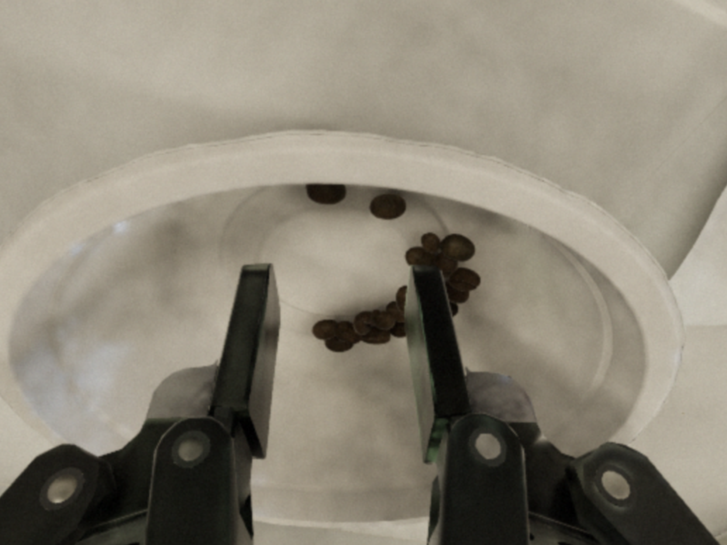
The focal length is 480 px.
(1) Would the gripper have to move left or right to meet the coffee bean at (389, 202)?
Solution: right
(2) What lateral correction lines the TCP up with the spot at pixel (154, 349), in centimetres? Round it.
Solution: left: 6cm
